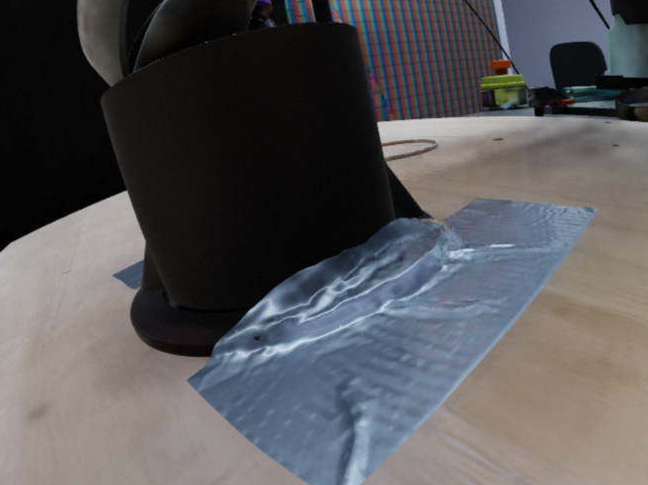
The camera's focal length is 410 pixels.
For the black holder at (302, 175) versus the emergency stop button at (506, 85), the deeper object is the emergency stop button.
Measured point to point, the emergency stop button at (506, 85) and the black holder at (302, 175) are 68.7 centimetres apart.
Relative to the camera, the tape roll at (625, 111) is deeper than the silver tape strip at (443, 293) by 28.9 centimetres.
